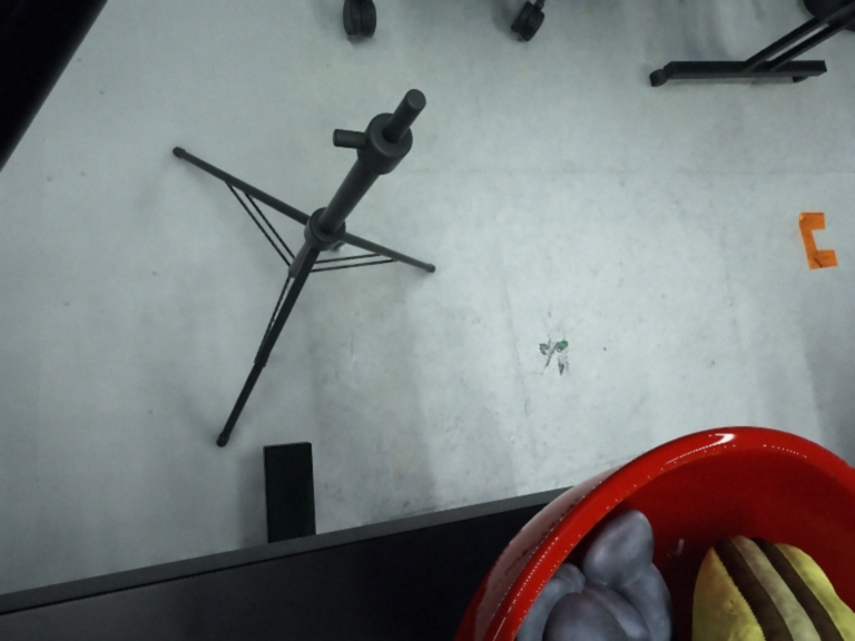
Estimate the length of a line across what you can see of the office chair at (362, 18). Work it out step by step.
Actual size ≈ 6.4 cm
Endpoints: (342, 18), (376, 18)
Apparent size = 376 − 342 = 34 px
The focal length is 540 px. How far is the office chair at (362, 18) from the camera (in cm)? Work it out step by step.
Depth = focal length × actual size / apparent size = 540 × 6.4 / 34 = 101.6 cm
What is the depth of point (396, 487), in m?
0.930
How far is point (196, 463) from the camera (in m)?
0.820
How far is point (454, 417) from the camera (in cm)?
98.5
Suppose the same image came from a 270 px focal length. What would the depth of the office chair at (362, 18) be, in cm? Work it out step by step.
Depth = focal length × actual size / apparent size = 270 × 6.4 / 34 = 50.8 cm
